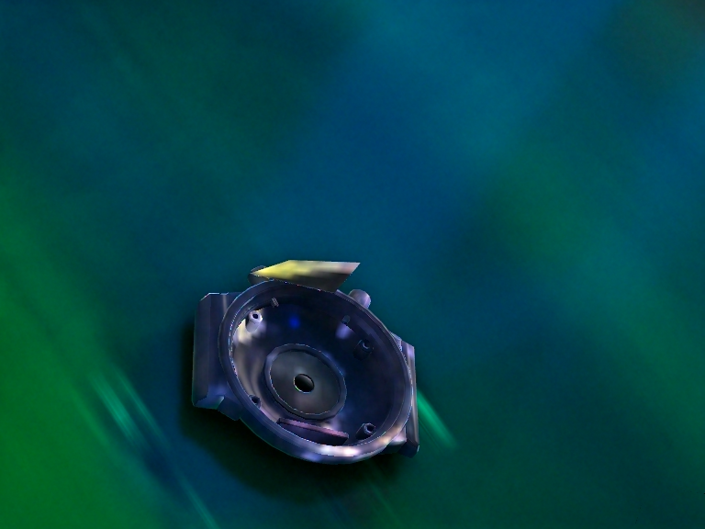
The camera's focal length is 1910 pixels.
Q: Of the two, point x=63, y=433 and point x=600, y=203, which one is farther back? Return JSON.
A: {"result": "point x=600, y=203"}
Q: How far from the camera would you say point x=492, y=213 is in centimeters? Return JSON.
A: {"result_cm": 46.6}
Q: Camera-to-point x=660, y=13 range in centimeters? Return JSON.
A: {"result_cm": 54.9}
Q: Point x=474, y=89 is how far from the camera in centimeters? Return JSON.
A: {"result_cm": 49.2}
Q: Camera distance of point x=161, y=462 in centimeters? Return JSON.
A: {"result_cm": 38.0}
